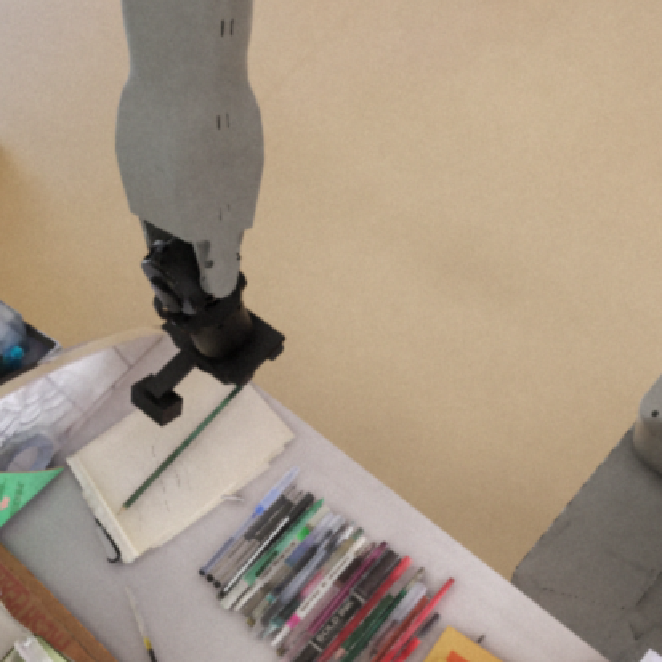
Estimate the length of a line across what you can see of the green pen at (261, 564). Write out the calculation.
True span ≈ 13.9 cm
Edge pixels: (222, 606), (324, 498)
Apparent span = √((324 - 222)² + (606 - 498)²) = 149 px
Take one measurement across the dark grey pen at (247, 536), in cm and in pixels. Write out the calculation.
True span ≈ 12.3 cm
Edge pixels: (208, 579), (296, 484)
Apparent span = √((296 - 208)² + (579 - 484)²) = 129 px
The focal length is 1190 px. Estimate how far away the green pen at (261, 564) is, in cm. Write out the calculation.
Distance = focal length × true span / apparent span = 1190 × 13.9 / 149 = 111.0 cm
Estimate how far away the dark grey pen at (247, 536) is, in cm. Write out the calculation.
Distance = focal length × true span / apparent span = 1190 × 12.3 / 129 = 113.5 cm
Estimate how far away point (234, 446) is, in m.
1.201
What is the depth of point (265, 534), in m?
1.151
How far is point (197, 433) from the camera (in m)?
1.194
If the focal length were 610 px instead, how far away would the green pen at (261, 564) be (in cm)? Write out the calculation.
Distance = focal length × true span / apparent span = 610 × 13.9 / 149 = 56.9 cm
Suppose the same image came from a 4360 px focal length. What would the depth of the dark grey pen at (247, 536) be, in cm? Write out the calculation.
Distance = focal length × true span / apparent span = 4360 × 12.3 / 129 = 415.7 cm
